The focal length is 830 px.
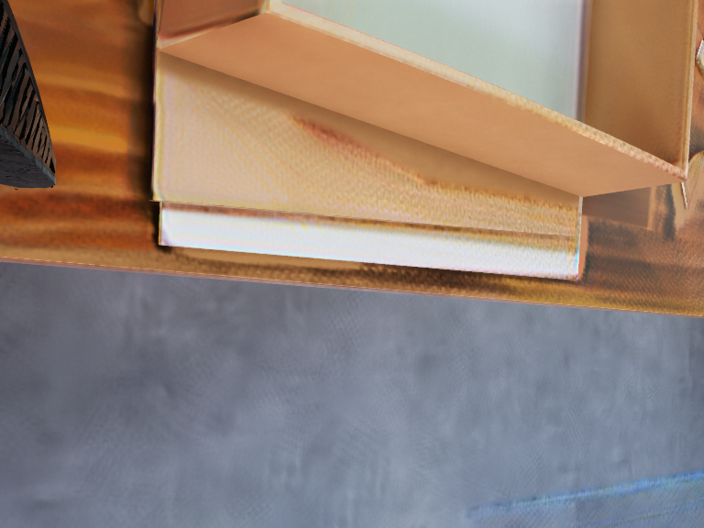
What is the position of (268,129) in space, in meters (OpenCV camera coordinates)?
(-0.033, -0.053, 0.328)

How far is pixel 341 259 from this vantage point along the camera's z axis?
0.355m

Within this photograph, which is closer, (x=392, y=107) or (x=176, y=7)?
(x=176, y=7)

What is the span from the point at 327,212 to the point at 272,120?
4.4 centimetres

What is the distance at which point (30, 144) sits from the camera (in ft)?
0.542

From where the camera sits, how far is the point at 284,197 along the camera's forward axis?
0.332 meters

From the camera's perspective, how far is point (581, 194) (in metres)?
0.458

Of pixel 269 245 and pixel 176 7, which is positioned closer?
pixel 176 7

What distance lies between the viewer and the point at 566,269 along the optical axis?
18.02 inches

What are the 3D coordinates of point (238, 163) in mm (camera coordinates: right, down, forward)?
(-43, -38, 319)

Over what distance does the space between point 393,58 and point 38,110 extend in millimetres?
151

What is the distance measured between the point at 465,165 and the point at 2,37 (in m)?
0.278

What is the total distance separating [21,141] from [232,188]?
158mm

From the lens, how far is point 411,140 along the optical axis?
37.9 centimetres

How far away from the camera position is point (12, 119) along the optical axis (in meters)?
0.155

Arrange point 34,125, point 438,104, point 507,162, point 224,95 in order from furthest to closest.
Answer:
point 507,162
point 438,104
point 224,95
point 34,125

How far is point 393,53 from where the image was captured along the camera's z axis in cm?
29.3
